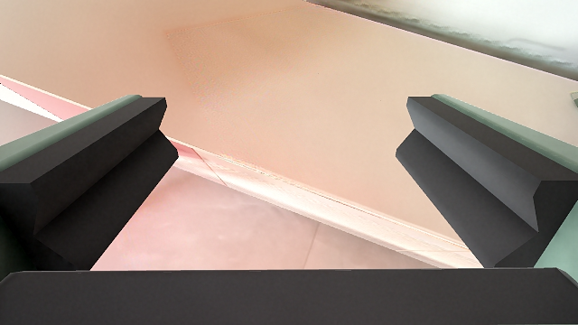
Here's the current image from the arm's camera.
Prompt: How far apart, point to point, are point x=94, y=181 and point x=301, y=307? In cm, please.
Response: Approximately 5.7 centimetres.

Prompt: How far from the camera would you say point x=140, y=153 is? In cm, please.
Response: Approximately 7.4 centimetres.

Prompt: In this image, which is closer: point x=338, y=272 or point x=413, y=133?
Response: Point x=338, y=272.

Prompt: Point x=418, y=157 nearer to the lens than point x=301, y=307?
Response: No.

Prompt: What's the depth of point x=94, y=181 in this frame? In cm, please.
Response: Approximately 5.7 centimetres.

